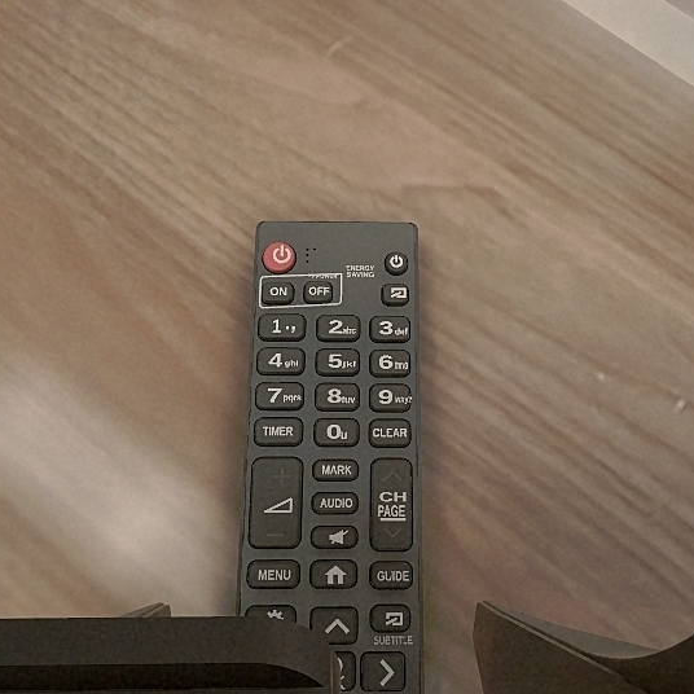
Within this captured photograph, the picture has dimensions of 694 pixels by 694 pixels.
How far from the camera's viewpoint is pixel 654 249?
0.198 metres

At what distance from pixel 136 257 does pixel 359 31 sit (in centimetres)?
9.5

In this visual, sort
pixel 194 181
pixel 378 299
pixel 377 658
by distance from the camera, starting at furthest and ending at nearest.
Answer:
pixel 194 181 > pixel 378 299 > pixel 377 658

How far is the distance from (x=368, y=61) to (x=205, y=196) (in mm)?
64

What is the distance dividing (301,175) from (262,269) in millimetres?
37

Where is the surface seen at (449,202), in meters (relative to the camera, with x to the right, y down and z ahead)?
(0.030, -0.042, 0.199)

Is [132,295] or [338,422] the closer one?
[338,422]

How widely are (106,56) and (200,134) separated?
38 millimetres

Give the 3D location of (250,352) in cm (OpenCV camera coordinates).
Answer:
(-2.4, 0.1, 17.6)

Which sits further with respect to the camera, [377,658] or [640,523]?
[640,523]

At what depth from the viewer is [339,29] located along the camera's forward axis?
0.686ft

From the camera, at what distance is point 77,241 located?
0.643 ft

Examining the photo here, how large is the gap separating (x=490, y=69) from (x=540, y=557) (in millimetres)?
140

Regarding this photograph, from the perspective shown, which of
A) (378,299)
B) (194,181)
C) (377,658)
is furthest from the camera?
(194,181)

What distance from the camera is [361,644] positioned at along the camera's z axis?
0.524 feet

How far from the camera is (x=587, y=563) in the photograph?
0.182m

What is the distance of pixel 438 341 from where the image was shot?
0.192m

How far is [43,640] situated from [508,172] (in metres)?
0.186

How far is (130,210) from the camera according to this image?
7.79 inches

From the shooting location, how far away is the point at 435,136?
203mm

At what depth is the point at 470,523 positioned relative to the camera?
18.3 centimetres

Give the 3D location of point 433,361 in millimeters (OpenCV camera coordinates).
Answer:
(24, 4, 191)

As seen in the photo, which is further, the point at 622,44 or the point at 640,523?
the point at 622,44
